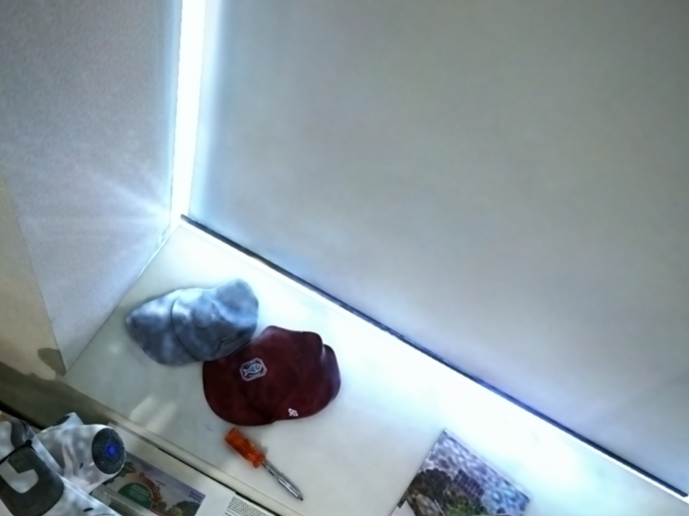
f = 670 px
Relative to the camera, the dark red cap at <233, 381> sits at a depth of 1.31 meters.
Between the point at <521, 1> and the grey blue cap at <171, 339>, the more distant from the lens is the grey blue cap at <171, 339>.
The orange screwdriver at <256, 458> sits 1.25 meters from the camera.
